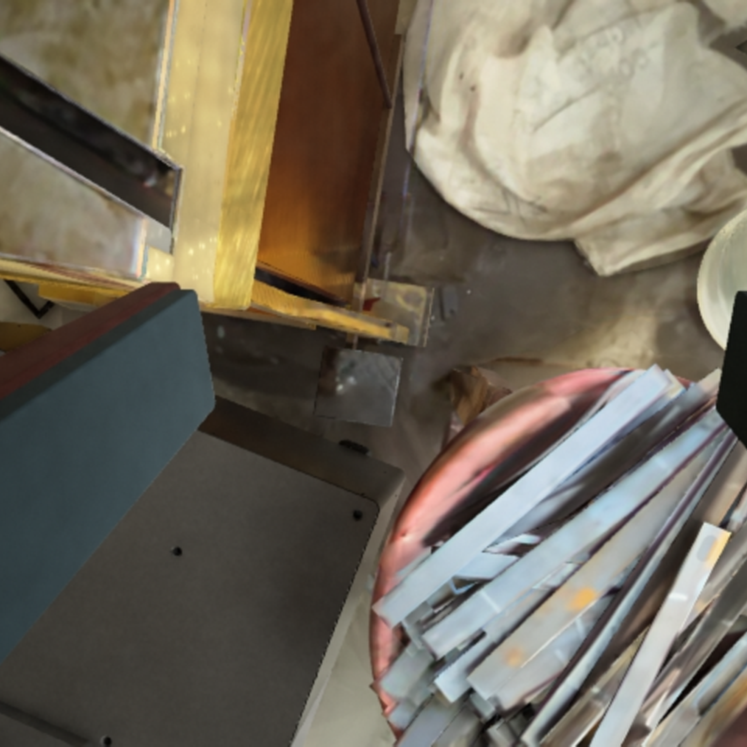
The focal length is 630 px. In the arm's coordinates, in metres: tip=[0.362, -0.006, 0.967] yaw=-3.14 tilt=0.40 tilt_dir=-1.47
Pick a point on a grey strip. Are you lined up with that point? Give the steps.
Grey strip: pixel (646, 654)
Spot straight below the gripper: (490, 361)
Gap right in the picture: about 0.115 m
Gap up in the picture: about -0.210 m
Picture right, in the arm's axes = (cos(yaw), sin(yaw)) = (cos(-3.14), sin(-3.14)) = (-1.000, -0.002)
Picture up, in the arm's axes = (-sin(yaw), cos(yaw)) = (0.002, -1.000)
Move = gap right * picture right + gap up * picture up = 0.115 * (-1.000, -0.002) + (-0.210) * (0.002, -1.000) = (-0.115, 0.210) m
Goal = tip + move = (0.362, -0.006) + (-0.115, 0.210) = (0.247, 0.204) m
Length of the move = sqrt((-0.115)^2 + 0.210^2) = 0.239 m
Lined up (within 0.02 m)? 0.239 >= 0.02, so no
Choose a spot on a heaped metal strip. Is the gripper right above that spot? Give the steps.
Heaped metal strip: pixel (526, 571)
Spot straight below the gripper: (490, 361)
Gap right in the picture: about 0.031 m
Gap up in the picture: about -0.157 m
Picture right, in the arm's axes = (cos(yaw), sin(yaw)) = (cos(-3.14), sin(-3.14)) = (-1.000, -0.002)
Picture up, in the arm's axes = (-sin(yaw), cos(yaw)) = (0.002, -1.000)
Move = gap right * picture right + gap up * picture up = 0.031 * (-1.000, -0.002) + (-0.157) * (0.002, -1.000) = (-0.031, 0.157) m
Goal = tip + move = (0.362, -0.006) + (-0.031, 0.157) = (0.331, 0.151) m
Length of the move = sqrt((-0.031)^2 + 0.157^2) = 0.160 m
Lined up (within 0.02 m)? 0.160 >= 0.02, so no
